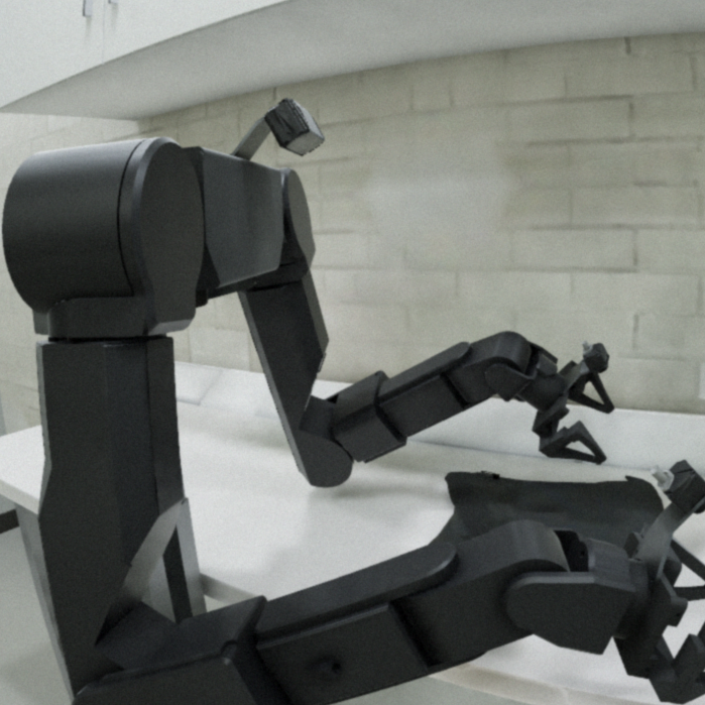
Prompt: distance from camera to the spot at column 574, row 80? Tell me briefly.
Response: 39.0 inches, roughly.

Prompt: Estimate the extra distance from the camera to the spot at column 139, row 94 compared with the spot at column 258, row 195. Tell me briefly.
Response: It's 24.9 inches farther away.

Prompt: Please determine how far apart the spot at column 650, row 542 and the spot at column 574, row 80 are. Tell me briefly.
Response: About 32.8 inches.

Prompt: From where this photo was taken, how far away is the spot at column 32, row 412? Tell me briefly.
Response: Its depth is about 86.0 inches.

Prompt: Compared to the spot at column 180, row 594, how much farther from the lens is the spot at column 690, row 112? Tell me briefly.
Response: Roughly 5.4 inches.

Prompt: Camera-to-spot at column 650, row 542 range? Tell me briefly.
Response: That's 16.2 inches.

